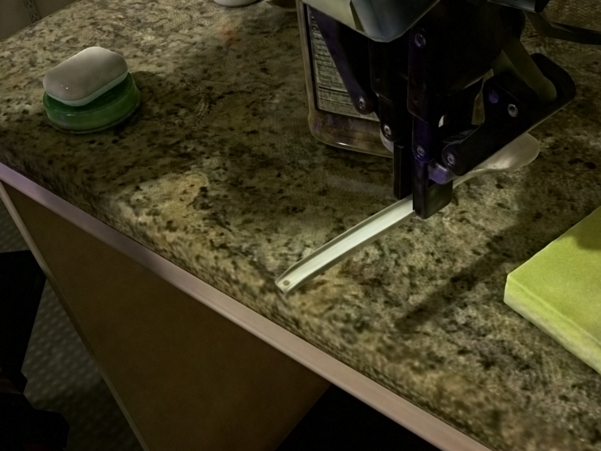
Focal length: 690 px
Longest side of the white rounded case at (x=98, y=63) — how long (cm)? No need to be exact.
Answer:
Around 6 centimeters, longest side.
